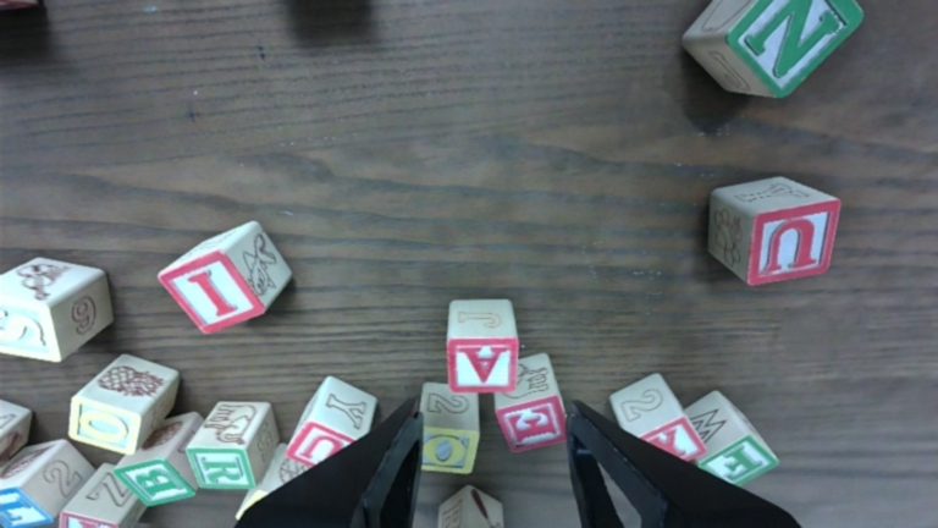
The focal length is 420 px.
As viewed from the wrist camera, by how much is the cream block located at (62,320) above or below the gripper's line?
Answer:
Up by 22 mm
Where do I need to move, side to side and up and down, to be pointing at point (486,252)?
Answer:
Left by 1 mm / up by 45 mm
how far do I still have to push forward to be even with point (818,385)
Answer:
About 67 mm
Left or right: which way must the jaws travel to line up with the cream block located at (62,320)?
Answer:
Left
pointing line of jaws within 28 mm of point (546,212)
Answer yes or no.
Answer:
No
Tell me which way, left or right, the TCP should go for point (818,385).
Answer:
Right
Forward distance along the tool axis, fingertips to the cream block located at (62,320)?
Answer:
About 31 mm
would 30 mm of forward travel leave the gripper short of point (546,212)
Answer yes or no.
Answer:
Yes
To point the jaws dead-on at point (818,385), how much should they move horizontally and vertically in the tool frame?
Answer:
Right by 179 mm / down by 33 mm
